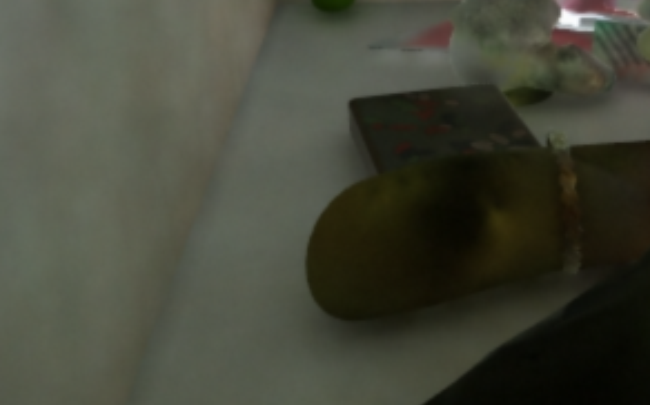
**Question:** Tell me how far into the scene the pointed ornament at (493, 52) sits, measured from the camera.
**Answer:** About 23.1 inches

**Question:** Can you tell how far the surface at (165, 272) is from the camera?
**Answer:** About 18.1 inches

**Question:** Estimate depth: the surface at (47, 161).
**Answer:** About 12.6 inches

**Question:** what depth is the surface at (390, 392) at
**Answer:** About 15.4 inches

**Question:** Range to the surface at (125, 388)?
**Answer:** About 15.7 inches

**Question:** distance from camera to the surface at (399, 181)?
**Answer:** About 16.2 inches

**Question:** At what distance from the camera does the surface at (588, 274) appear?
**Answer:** About 17.8 inches

